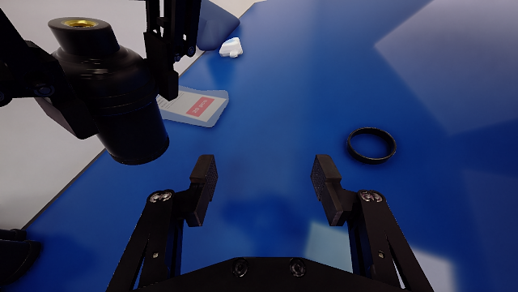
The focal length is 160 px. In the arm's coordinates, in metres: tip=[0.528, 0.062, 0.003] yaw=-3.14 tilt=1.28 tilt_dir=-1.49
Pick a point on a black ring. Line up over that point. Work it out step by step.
Black ring: at (354, 153)
Spot straight below the gripper: (280, 207)
Gap right in the picture ≈ 0.075 m
Gap up in the picture ≈ 0.042 m
Picture right, in the arm's axes = (cos(yaw), sin(yaw)) = (cos(-3.14), sin(-3.14)) = (-1.000, -0.002)
Picture up, in the arm's axes = (-sin(yaw), cos(yaw)) = (0.002, -1.000)
Move = gap right · picture right + gap up · picture up = 0.075 · (-1.000, -0.002) + 0.042 · (0.002, -1.000) = (-0.075, -0.042) m
New position = tip + move = (0.528, 0.062) + (-0.075, -0.042) = (0.453, 0.020) m
Length of the move = √((-0.075)² + (-0.042)²) = 0.086 m
Lined up before moving (within 0.02 m)? 0.086 ≥ 0.02, so no
